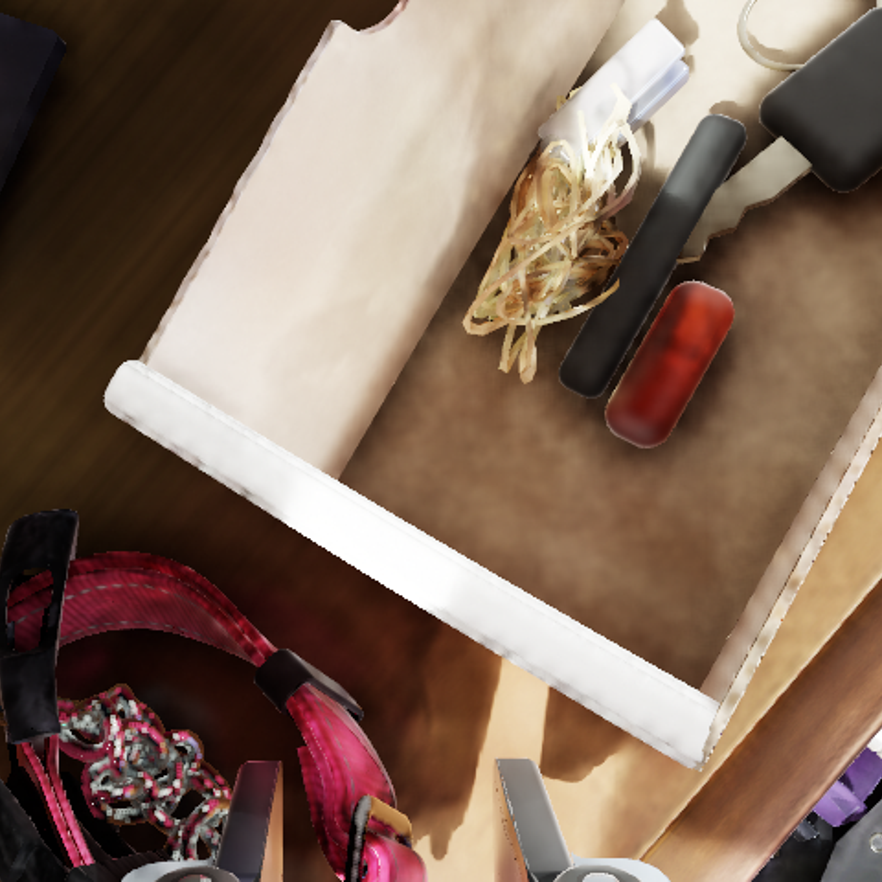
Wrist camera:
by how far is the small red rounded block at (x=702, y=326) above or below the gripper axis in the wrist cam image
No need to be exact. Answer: Up 8 cm.
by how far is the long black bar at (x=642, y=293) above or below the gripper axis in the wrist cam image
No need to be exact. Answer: Up 8 cm.
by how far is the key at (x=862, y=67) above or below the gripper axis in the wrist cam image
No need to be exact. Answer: Up 12 cm.
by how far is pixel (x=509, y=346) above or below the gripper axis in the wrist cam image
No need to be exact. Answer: Up 7 cm.
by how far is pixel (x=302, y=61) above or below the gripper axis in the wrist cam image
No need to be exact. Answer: Up 13 cm.
